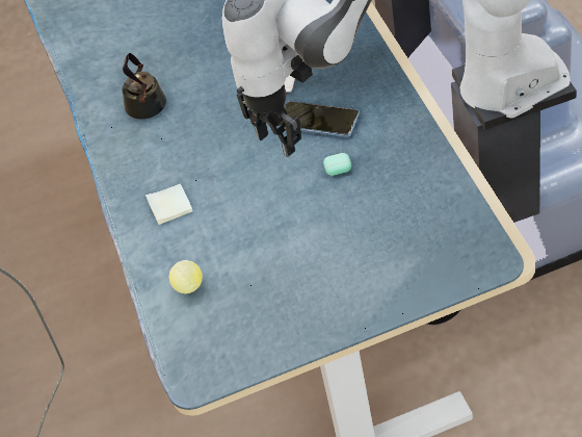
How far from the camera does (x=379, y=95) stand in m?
2.729

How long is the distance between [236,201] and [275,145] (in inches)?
6.44

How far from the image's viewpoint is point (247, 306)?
7.962 ft

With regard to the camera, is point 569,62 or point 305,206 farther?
point 569,62

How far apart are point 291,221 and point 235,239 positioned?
116 millimetres

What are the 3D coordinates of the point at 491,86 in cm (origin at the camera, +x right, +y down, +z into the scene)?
(40.1, -26.3, 258.7)

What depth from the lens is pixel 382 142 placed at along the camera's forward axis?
264.3 centimetres

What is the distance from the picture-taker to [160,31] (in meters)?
2.957

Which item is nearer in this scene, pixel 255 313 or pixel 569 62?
pixel 255 313

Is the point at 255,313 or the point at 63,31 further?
the point at 63,31

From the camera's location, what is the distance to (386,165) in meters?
2.600

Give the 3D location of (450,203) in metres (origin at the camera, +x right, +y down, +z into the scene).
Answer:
(0.310, -0.029, 2.514)

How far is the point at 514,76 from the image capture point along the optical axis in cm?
257.0

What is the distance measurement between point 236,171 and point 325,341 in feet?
1.549

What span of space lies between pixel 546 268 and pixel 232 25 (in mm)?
1319

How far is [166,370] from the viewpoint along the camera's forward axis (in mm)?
2360

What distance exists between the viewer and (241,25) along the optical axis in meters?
2.093
